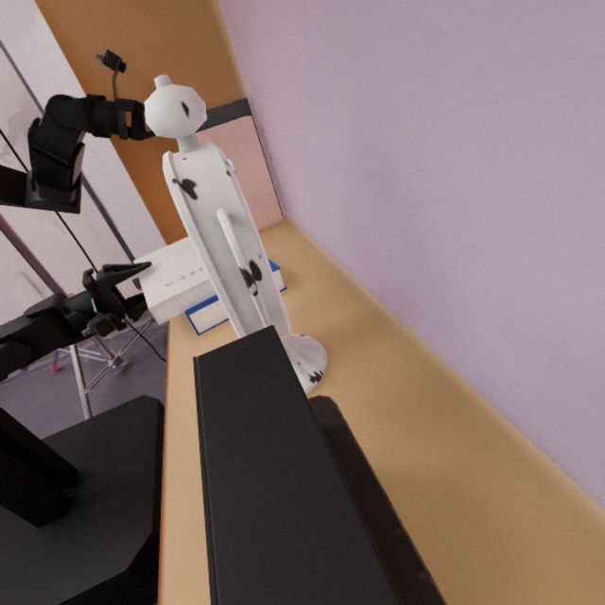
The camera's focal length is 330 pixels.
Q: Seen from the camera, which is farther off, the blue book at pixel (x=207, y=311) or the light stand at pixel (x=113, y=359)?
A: the light stand
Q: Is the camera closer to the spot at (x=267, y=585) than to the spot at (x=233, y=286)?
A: yes
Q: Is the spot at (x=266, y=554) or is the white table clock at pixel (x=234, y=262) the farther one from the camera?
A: the white table clock at pixel (x=234, y=262)
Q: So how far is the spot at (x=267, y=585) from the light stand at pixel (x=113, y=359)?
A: 1994mm
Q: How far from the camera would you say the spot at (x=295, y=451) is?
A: 108mm
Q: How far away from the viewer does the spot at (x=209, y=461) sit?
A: 113mm
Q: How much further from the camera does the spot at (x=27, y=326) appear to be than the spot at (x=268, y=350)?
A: 349mm
